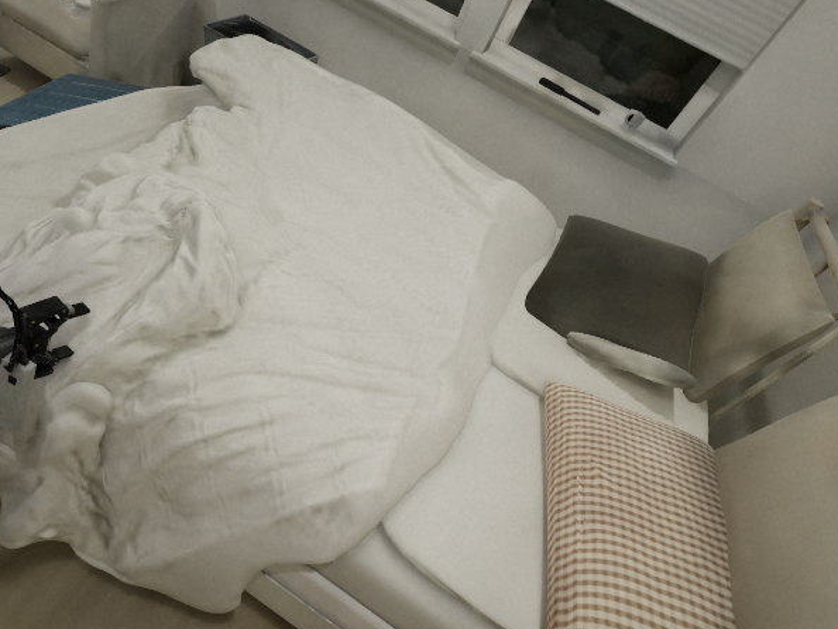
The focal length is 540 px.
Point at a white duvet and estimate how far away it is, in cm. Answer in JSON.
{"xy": [203, 398], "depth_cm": 95.0}
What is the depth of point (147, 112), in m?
1.608
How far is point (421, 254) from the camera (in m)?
1.444
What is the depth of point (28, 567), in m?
1.328
